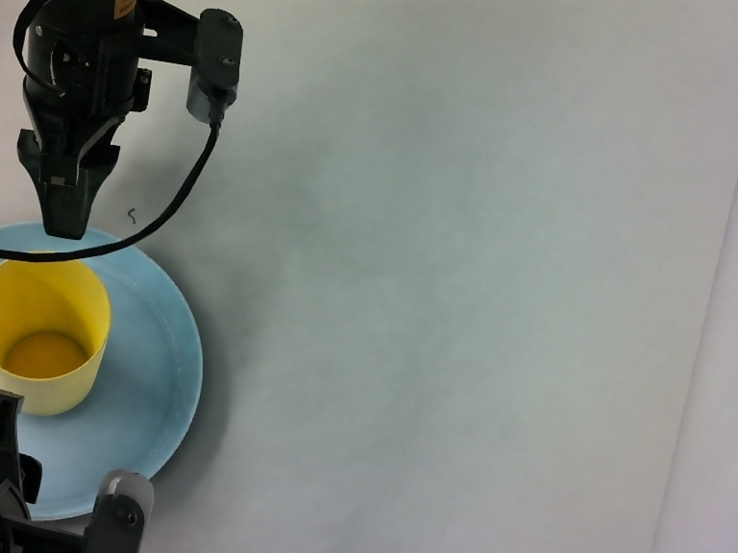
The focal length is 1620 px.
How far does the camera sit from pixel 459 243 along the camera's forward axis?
1020 millimetres

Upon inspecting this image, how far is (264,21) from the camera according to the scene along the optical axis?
106.9cm

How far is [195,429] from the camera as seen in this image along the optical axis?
94.2cm

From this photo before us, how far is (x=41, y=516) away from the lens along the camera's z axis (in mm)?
885

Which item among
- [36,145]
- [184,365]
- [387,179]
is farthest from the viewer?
[387,179]

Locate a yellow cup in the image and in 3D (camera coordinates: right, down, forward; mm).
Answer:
(56, 323), at (-182, 27, 942)

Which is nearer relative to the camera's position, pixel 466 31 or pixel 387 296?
pixel 387 296

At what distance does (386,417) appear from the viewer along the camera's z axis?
963 mm

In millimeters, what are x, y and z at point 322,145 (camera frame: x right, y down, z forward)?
(-30, -84, 1035)

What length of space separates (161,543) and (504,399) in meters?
0.22

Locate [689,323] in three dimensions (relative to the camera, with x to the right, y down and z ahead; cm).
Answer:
(20.0, 2.9, 101.9)

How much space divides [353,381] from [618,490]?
6.67 inches

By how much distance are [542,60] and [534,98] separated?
0.103 ft

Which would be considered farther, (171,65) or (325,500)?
(171,65)

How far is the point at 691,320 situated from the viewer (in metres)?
1.02

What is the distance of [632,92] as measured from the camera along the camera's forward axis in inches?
42.81

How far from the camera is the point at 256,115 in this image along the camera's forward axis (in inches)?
40.85

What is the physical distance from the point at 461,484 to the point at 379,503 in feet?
0.17
